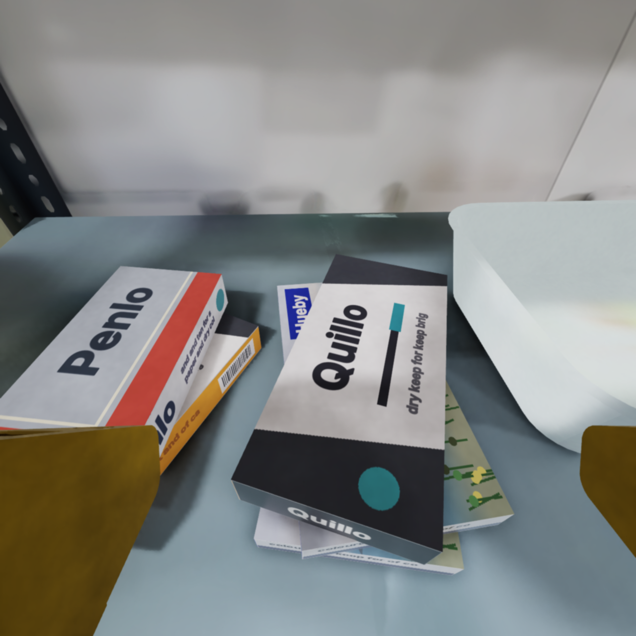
Tell me whether the pen box near (240, 341) is left or right of the end effector.
left
Give the horizontal offset in the image from the fingertips to the point at (521, 504). In cm, please.
right 8.9
The point at (36, 405) on the left side of the tool?
Yes.
Quick one: is the point at (211, 234) leftward of the tool tip?
Yes.
Distance the end effector must still advance to draw even with the pen box near (240, 341) in cm? Just the number.
13.2
